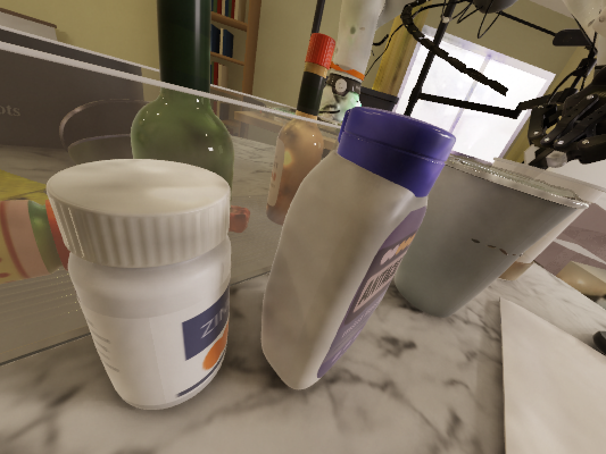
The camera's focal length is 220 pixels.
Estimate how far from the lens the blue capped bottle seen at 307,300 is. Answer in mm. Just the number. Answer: 82
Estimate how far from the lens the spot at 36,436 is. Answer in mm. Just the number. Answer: 93
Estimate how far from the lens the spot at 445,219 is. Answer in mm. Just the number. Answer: 151
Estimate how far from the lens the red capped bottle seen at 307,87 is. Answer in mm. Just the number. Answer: 199
